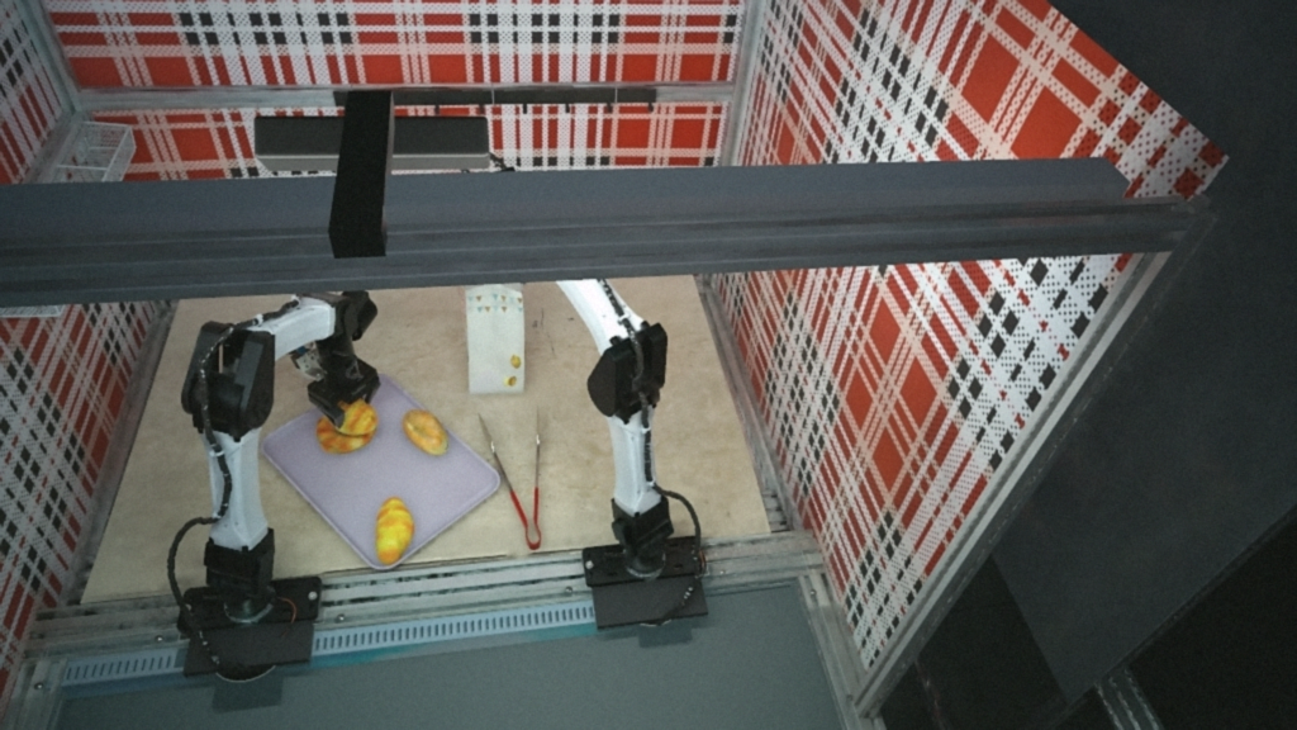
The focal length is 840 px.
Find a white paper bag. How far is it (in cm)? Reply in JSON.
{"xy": [500, 317], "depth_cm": 151.7}
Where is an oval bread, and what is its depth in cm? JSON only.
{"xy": [437, 441], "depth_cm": 151.1}
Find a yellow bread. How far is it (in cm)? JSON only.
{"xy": [390, 526], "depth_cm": 137.9}
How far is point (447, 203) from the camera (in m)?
0.52
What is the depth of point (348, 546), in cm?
139.1
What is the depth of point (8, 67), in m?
1.29
